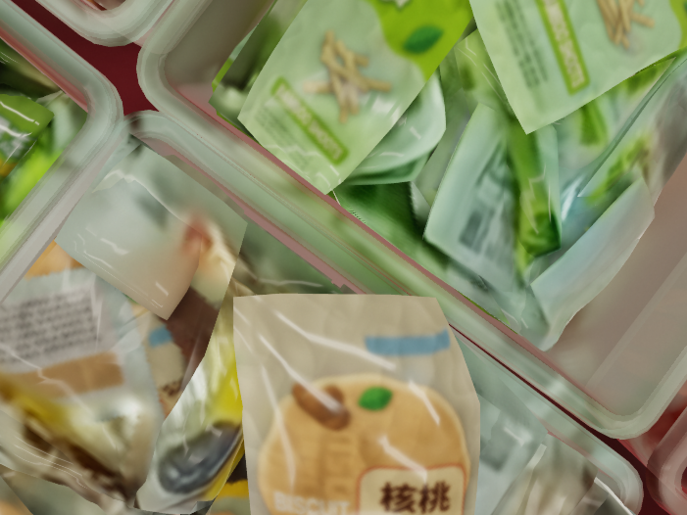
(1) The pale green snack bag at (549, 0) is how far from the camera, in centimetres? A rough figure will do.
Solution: Looks like 25 centimetres.
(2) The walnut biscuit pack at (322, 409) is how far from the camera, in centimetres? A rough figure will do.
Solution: Looks like 20 centimetres.
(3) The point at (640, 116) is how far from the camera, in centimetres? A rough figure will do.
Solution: Looks like 30 centimetres.
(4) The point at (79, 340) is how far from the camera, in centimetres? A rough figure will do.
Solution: Looks like 20 centimetres.
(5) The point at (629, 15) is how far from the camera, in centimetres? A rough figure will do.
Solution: Looks like 28 centimetres.
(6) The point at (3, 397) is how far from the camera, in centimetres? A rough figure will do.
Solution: Looks like 20 centimetres.
